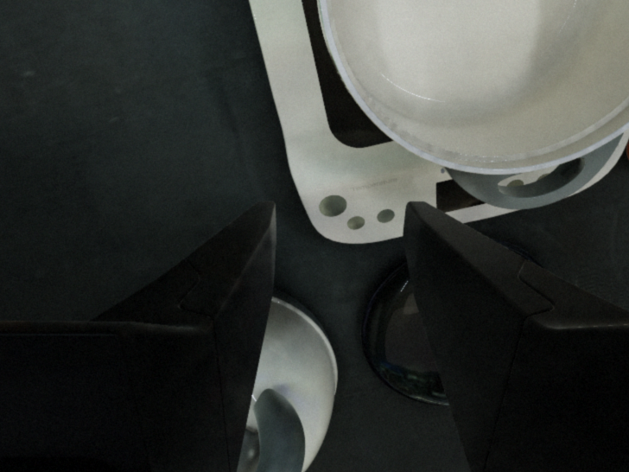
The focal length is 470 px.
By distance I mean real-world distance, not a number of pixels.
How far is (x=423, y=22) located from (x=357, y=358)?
7.78 inches

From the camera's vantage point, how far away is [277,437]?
0.640ft

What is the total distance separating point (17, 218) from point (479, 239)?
0.794 feet

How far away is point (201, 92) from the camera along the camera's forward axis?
219 mm

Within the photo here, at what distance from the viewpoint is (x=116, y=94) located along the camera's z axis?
21.7 cm

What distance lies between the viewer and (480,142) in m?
0.166

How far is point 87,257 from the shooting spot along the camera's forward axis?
254 millimetres

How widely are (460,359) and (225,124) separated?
177 mm

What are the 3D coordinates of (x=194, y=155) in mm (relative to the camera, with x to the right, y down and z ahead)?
(-61, -42, 233)

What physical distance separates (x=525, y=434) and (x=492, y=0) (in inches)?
6.55

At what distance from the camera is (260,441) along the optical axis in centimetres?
20.2

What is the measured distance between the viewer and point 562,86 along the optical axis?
0.176 metres

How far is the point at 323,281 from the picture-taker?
0.270 metres

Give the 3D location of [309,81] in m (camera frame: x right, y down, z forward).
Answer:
(-0.002, -0.064, 0.187)

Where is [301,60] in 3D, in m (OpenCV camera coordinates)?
(-0.006, -0.072, 0.183)

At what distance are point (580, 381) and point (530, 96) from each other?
161 mm

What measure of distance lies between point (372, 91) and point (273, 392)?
0.142m

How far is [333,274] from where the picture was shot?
10.58 inches
